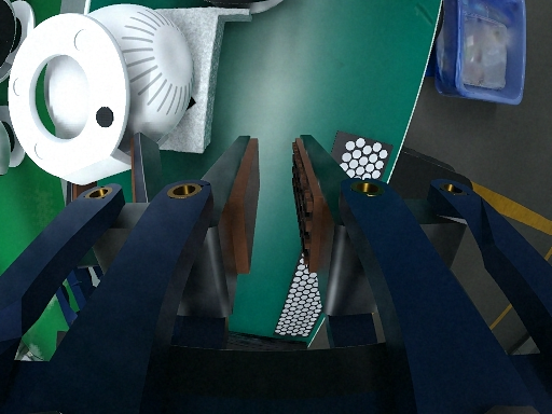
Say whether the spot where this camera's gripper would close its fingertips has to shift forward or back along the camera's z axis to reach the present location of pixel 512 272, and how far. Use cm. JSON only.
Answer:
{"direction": "back", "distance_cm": 7.9}

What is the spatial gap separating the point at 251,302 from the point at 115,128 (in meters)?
0.320

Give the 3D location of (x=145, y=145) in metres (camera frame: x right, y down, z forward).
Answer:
(-0.071, -0.034, 0.134)

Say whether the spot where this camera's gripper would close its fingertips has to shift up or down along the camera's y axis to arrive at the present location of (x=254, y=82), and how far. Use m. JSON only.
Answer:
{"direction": "up", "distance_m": 0.097}

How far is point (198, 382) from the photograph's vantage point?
20 mm

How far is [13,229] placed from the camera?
0.304 metres

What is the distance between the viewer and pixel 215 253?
4.5 cm

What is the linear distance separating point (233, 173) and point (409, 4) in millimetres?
263

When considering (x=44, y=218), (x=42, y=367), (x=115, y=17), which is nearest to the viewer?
(x=42, y=367)

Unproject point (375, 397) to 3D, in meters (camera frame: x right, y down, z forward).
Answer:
(0.008, 0.016, 0.018)

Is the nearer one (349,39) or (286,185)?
(349,39)

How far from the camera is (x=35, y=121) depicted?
0.102m

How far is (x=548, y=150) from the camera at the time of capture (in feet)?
3.302

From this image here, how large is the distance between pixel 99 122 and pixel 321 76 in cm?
19.3

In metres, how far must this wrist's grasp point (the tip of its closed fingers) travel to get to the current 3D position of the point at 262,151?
0.165

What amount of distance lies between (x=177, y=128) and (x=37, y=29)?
0.142 m

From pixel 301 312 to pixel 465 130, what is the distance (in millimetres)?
1115

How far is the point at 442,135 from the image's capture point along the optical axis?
988 mm

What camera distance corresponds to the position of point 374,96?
23.8cm

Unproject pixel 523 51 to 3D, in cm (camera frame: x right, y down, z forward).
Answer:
(91.5, -57.6, 58.4)

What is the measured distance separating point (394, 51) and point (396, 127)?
0.079 meters

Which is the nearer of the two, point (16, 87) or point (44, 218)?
point (16, 87)

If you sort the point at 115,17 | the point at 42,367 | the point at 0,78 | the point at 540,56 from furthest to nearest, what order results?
the point at 540,56 → the point at 0,78 → the point at 115,17 → the point at 42,367

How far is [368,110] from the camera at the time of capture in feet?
0.803

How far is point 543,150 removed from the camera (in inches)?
39.68

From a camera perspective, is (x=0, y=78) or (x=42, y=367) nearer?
(x=42, y=367)

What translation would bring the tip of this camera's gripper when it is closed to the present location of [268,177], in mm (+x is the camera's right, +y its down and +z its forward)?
(-7, -14, 174)
